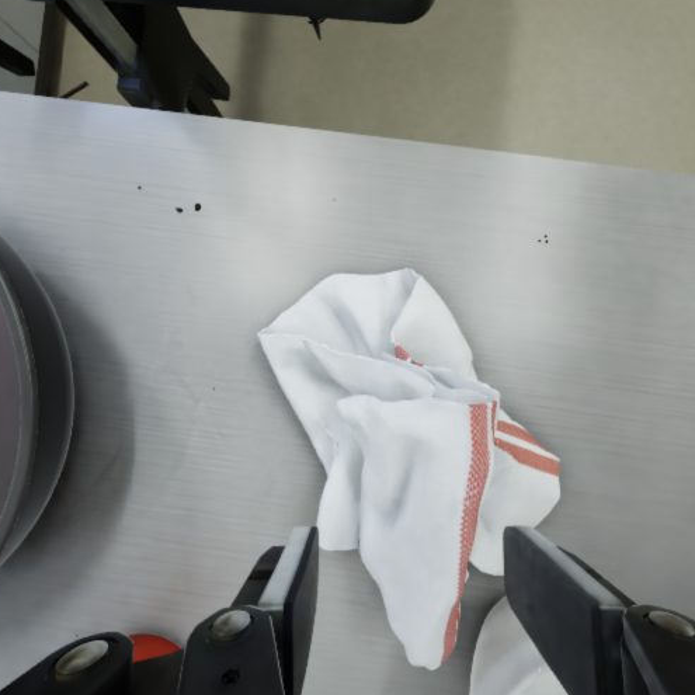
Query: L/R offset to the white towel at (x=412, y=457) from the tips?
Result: About 10 mm to the right.
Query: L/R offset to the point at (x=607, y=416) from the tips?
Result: About 151 mm to the right.
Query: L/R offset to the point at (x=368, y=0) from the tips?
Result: About 10 mm to the left.
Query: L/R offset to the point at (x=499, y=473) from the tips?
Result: About 67 mm to the right.
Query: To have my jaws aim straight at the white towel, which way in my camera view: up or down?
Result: Up in the wrist-cam view.
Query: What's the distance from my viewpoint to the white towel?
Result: The white towel sits about 154 mm away.
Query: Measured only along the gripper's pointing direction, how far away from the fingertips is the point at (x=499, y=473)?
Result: Around 98 mm to go.
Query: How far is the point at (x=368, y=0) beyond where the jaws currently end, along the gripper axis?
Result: 58 mm or so.
